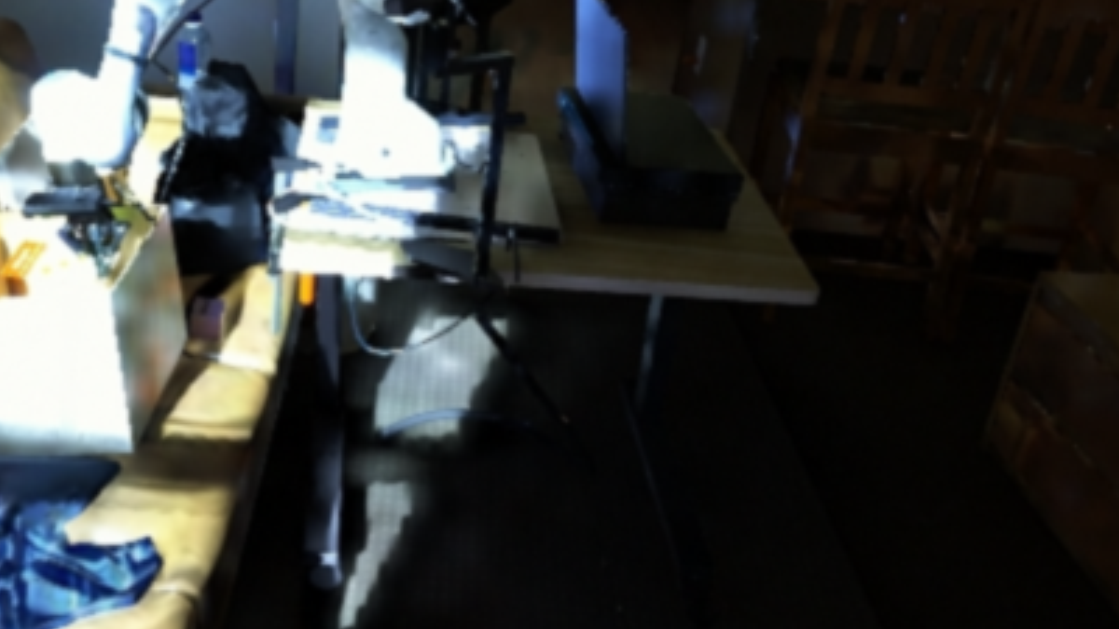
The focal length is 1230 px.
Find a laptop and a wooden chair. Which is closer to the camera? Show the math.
Laptop: pixel (681, 143), depth: about 222.7 cm
Wooden chair: pixel (879, 93), depth: about 306.5 cm
Compare the depths: 222.7 < 306.5
Closer to the camera: laptop
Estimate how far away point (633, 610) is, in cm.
233.5
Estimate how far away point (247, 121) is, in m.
2.439
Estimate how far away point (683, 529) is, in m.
2.371
